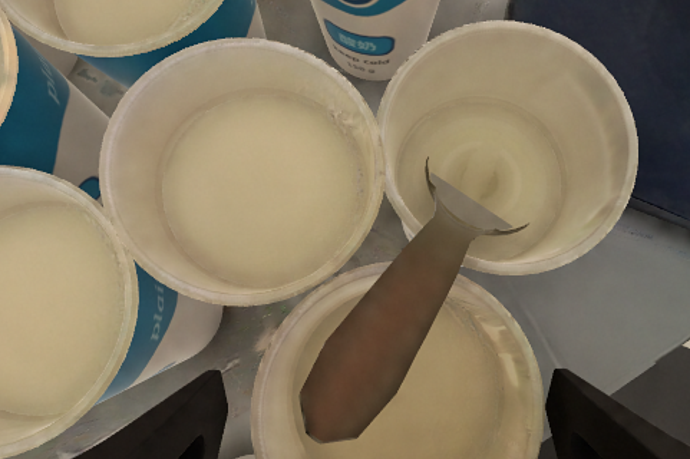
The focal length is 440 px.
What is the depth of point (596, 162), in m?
0.13
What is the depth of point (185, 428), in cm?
8.8
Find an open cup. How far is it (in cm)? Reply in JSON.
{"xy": [200, 167], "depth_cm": 13.2}
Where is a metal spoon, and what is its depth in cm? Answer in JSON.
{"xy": [375, 349], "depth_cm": 6.1}
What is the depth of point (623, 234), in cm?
20.7
